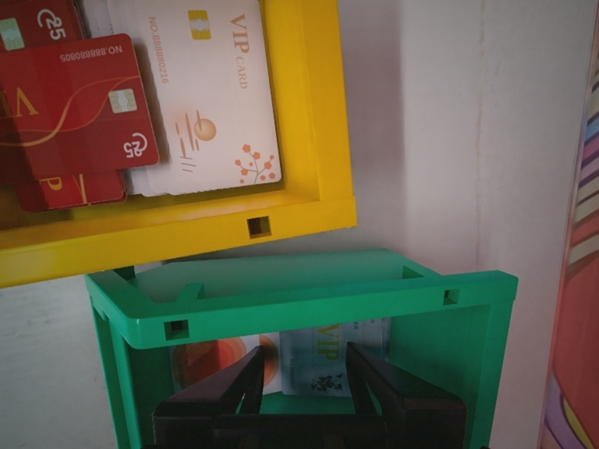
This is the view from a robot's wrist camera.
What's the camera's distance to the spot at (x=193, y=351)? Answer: 0.146 m
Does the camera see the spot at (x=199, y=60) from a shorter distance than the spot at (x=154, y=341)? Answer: No
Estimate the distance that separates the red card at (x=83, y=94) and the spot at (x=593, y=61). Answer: 0.359 m
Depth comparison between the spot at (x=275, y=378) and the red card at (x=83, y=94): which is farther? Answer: The spot at (x=275, y=378)
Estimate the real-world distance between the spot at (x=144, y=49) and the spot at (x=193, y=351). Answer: 0.162 m
